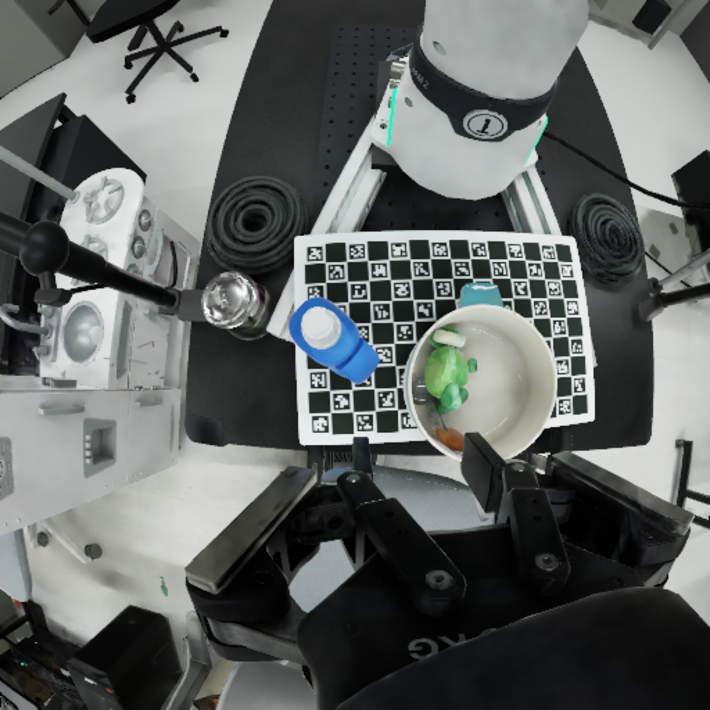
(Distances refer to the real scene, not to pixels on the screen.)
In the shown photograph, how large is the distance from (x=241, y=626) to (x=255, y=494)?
3.933 feet

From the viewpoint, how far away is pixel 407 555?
7.2cm

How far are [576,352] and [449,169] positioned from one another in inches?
8.72

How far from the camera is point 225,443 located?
1.250ft

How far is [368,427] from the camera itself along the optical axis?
323mm

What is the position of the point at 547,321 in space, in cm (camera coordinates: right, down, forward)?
(19.3, -3.4, 32.9)

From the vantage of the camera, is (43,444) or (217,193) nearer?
(217,193)

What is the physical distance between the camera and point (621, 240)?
0.37 metres

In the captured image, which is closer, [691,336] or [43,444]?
[43,444]

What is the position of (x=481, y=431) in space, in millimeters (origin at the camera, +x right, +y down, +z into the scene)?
(118, 72, 319)

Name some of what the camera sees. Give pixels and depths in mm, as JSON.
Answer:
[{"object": "shiny silver lid", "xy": [221, 302], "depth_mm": 320}, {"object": "blue bottle", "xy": [355, 357], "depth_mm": 237}]

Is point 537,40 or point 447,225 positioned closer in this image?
point 537,40

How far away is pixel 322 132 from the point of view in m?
0.40

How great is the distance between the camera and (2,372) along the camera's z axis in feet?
2.04

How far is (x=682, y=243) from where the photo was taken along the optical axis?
117.2 centimetres

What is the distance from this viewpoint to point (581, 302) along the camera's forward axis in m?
0.33

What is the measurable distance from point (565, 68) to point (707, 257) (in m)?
0.43

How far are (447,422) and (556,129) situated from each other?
1.528 ft
